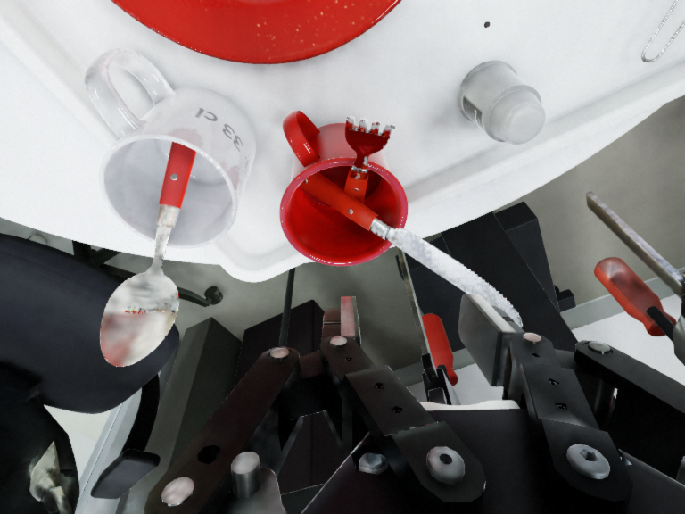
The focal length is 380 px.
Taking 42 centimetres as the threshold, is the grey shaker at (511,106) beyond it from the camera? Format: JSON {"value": false}
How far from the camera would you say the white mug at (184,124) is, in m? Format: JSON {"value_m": 0.23}
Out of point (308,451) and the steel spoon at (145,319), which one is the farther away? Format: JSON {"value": "point (308,451)"}
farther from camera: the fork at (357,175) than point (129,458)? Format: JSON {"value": false}
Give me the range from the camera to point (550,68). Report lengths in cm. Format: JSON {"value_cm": 29}
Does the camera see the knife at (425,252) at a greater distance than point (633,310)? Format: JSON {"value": false}
